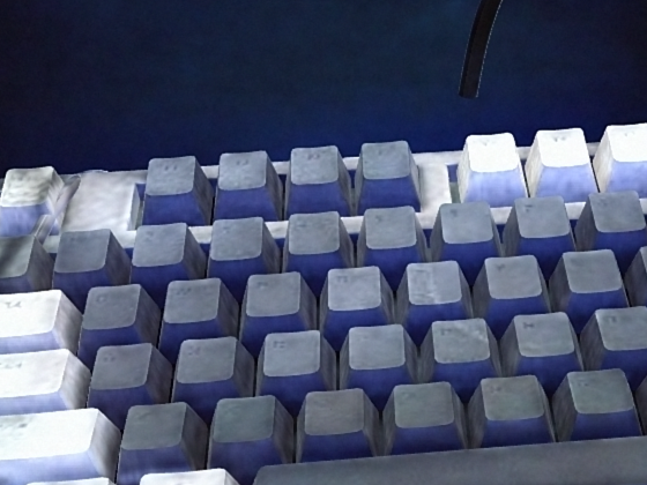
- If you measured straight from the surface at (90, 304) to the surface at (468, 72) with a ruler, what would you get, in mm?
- around 140 mm
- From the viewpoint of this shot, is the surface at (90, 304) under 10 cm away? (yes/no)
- no
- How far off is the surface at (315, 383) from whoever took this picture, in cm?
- around 27.1 cm
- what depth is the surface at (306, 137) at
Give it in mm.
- around 402 mm
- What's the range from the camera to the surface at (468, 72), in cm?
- around 36.6 cm
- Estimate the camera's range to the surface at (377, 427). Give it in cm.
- around 26.6 cm
